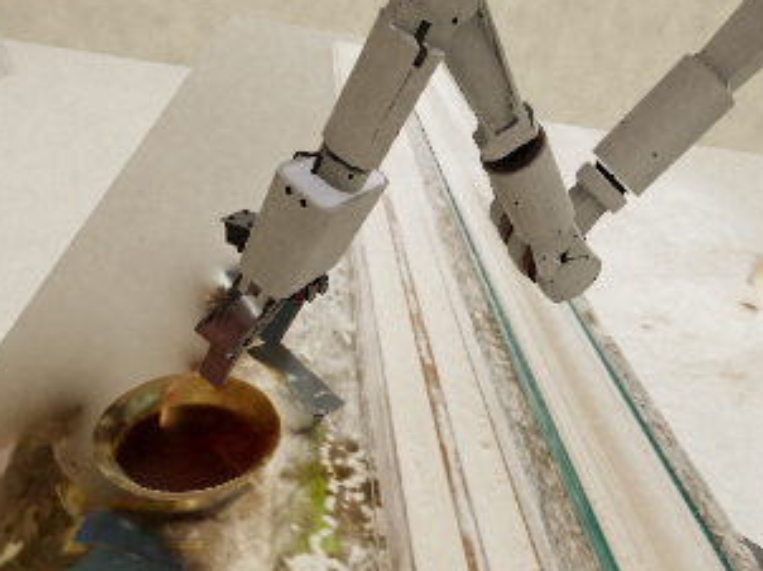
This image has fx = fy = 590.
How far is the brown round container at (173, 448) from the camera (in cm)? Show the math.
True size ~ 17.4 cm
Edges: (93, 435), (282, 435)
Size in the image = 282 - 93 = 189 px
Distance = focal length * true size / size in the image = 590 * 17.4 / 189 = 54.3 cm
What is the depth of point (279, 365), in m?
0.741
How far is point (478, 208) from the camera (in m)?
1.231
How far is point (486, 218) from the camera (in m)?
1.196
